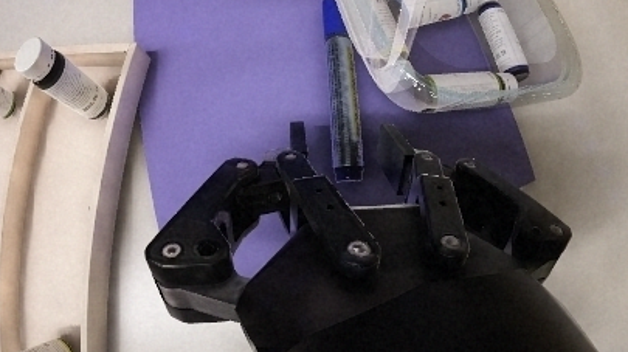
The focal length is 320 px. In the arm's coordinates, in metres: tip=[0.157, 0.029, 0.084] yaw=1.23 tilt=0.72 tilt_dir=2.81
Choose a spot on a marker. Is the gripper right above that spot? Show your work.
Marker: pixel (346, 106)
Where the gripper would land: (338, 141)
Gap right in the image ≈ 0.006 m
Gap up in the image ≈ 0.020 m
Image right, in the arm's axes = (cos(yaw), sin(yaw)) = (cos(1.23), sin(1.23)) = (0.334, 0.942)
Image up, in the arm's axes = (-sin(yaw), cos(yaw)) = (-0.942, 0.334)
Move = gap right × image right + gap up × image up = 0.006 × (0.334, 0.942) + 0.020 × (-0.942, 0.334) = (-0.017, 0.012) m
Target = tip + move = (0.157, 0.029) + (-0.017, 0.012) = (0.140, 0.041) m
Distance to move = √((-0.017)² + 0.012²) = 0.021 m
Lined up (within 0.02 m)? 0.021 ≥ 0.02, so no
